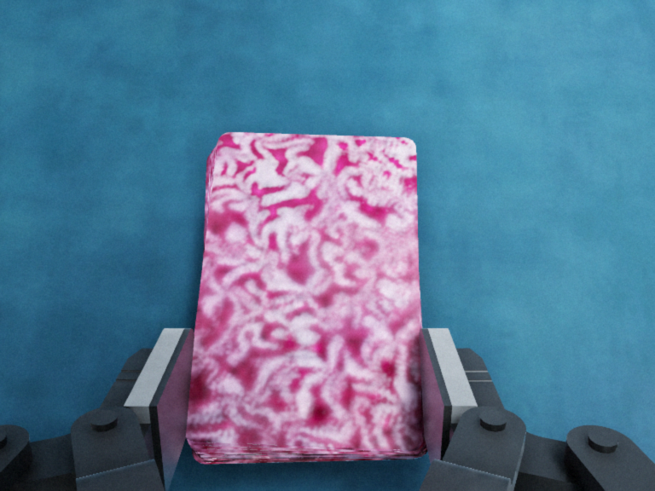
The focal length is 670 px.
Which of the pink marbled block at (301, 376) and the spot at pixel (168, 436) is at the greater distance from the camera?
the pink marbled block at (301, 376)

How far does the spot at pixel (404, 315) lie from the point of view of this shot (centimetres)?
around 17.0 centimetres

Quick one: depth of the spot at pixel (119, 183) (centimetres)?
around 22.5 centimetres

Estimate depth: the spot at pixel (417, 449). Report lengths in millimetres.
around 157 millimetres

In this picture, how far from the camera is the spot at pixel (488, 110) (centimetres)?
around 23.8 centimetres

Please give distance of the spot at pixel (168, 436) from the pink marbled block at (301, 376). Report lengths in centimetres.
around 3.6 centimetres

